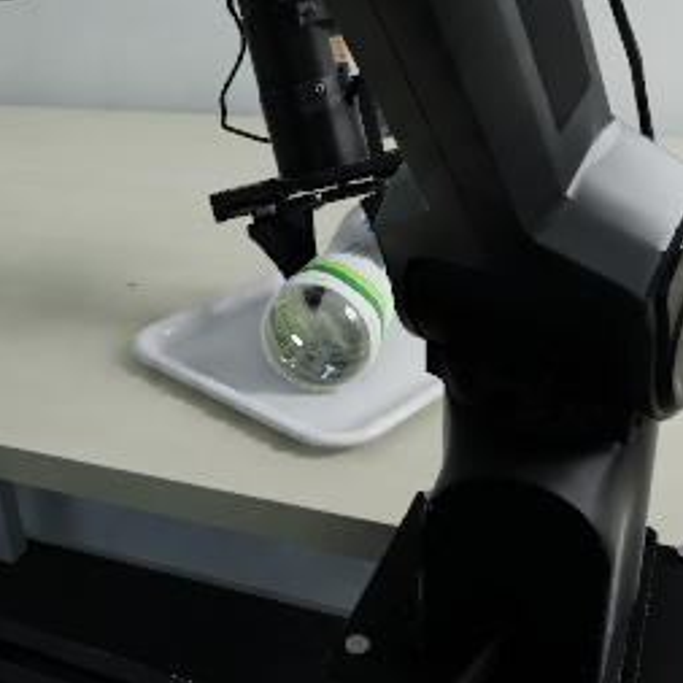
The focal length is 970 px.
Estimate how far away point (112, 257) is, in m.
0.782
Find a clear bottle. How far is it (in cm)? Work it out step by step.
Location: (322, 336)
Edges: (299, 270), (380, 343)
Size in pixels = √((380 − 299)² + (343 − 270)²) = 109 px
True size ≈ 6.1 cm
Depth = focal length × true size / size in pixels = 970 × 6.1 / 109 = 54.3 cm
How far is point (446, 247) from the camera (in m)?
0.284
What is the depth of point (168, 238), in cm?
81.3
